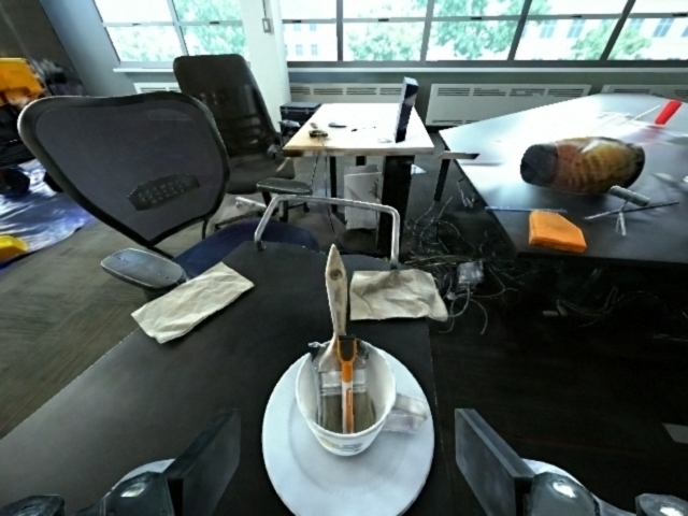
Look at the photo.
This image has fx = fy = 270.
**Question:** Can you tell how far the brown black cylinder near (555, 169) is from the camera?
**Answer:** Approximately 1072 mm.

**Question:** Tell me the distance between the camera and the desk near (396, 184).
**Answer:** Approximately 1368 mm.

**Question:** Need depth of the office chair near (151, 177) from the camera.
**Answer:** Approximately 918 mm.

**Question:** Is the paintbrush near (328, 413) more distant from the camera than 650 mm?
**Answer:** No.

**Question:** How far is the white mug near (306, 398) from the brown black cylinder near (555, 169)?
**Answer:** Approximately 1300 mm.

**Question:** Let me know the depth of the point at (414, 259).
**Answer:** Approximately 1634 mm.

**Question:** How far away from the viewer does the point at (557, 255) sit?
**Answer:** Approximately 803 mm.

